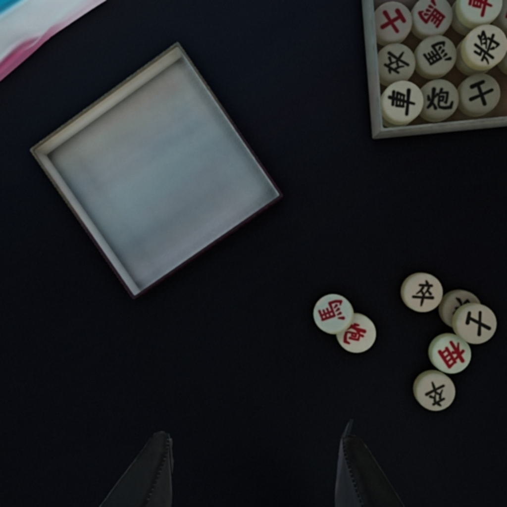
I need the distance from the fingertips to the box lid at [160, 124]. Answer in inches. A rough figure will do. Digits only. 10
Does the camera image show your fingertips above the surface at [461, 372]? no
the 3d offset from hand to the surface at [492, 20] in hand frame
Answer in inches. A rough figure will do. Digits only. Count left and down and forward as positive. -5, -3, +10
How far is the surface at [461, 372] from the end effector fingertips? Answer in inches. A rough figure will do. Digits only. 10
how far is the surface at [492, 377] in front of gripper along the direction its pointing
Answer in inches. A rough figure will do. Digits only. 7
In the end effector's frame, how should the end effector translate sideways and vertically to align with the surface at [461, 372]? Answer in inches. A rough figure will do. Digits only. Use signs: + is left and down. -5, +5
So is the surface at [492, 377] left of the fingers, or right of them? right
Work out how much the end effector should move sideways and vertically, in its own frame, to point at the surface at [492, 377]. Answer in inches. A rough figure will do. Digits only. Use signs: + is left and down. -6, +5
